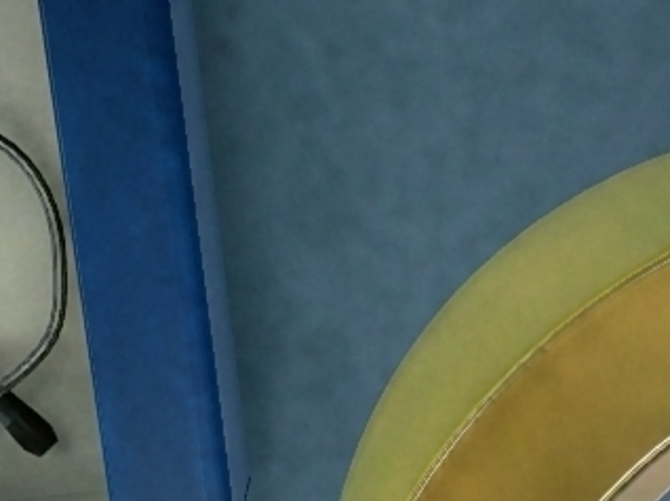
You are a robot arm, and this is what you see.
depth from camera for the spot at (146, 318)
24.4 cm

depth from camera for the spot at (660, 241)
12.7 cm

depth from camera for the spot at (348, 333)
28.1 cm

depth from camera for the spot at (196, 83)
26.7 cm

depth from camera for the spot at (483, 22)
27.4 cm

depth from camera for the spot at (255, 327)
28.1 cm

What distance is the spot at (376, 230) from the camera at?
27.9 cm

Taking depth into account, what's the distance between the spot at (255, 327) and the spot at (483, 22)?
6.1 cm

